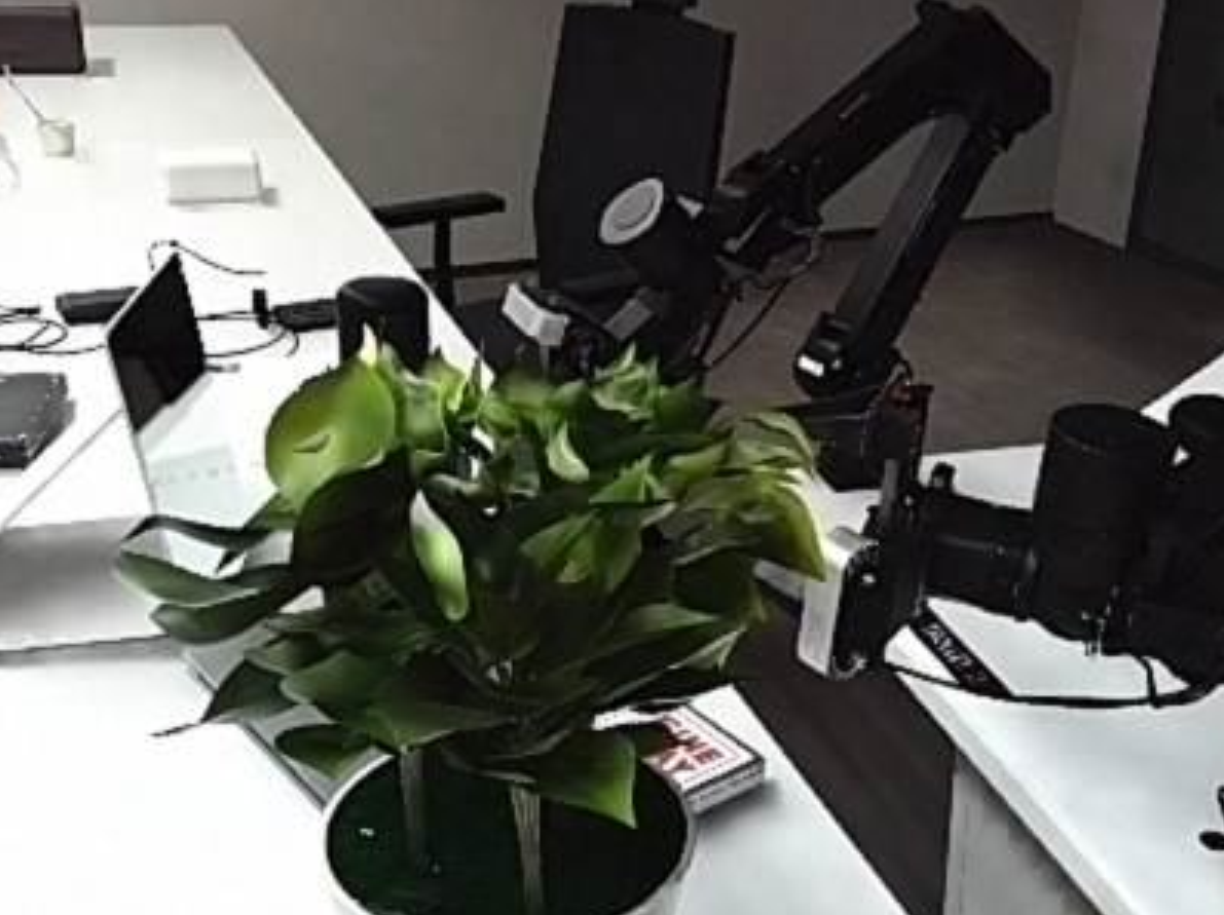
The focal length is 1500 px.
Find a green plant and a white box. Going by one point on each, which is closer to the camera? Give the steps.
Green plant: pixel (507, 848), depth ~ 62.3 cm
White box: pixel (220, 186), depth ~ 209.3 cm
Compare the depths: 62.3 < 209.3
Closer to the camera: green plant
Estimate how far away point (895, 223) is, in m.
1.240
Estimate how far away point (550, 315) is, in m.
1.065
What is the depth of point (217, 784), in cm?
87.7
